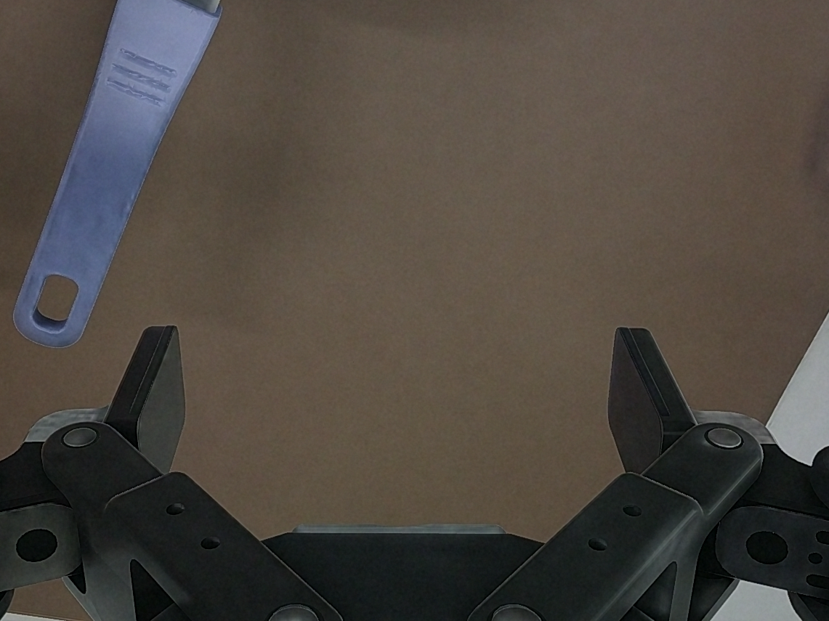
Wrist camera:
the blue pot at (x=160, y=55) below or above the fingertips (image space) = above
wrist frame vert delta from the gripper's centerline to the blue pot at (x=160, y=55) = 15 millimetres up
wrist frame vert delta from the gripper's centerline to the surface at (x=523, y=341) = 168 millimetres down
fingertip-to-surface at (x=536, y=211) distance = 331 millimetres
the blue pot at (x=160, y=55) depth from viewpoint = 400 millimetres
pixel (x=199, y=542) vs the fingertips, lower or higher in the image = lower
